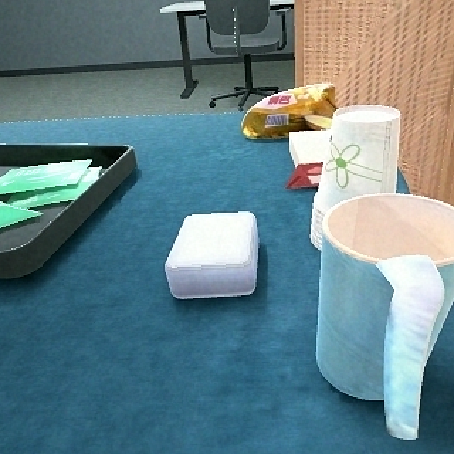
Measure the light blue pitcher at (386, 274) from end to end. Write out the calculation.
True size ≈ 12.0 cm
Opposite edges: (348, 394), (412, 195)
Apparent size = √((412 − 348)² + (394 − 195)²) = 209 px
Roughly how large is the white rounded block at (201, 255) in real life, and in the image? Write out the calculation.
True size ≈ 7.3 cm
Opposite edges: (167, 257), (258, 253)
Apparent size = √((258 − 167)² + (257 − 253)²) = 91 px
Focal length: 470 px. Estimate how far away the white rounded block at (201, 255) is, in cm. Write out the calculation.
Distance = focal length × true size ÷ apparent size = 470 × 7.3 ÷ 91 = 37.7 cm
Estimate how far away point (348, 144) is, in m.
0.36
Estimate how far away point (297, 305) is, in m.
0.35
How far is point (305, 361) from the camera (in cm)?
29.7
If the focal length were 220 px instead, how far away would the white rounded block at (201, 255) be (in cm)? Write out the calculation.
Distance = focal length × true size ÷ apparent size = 220 × 7.3 ÷ 91 = 17.6 cm
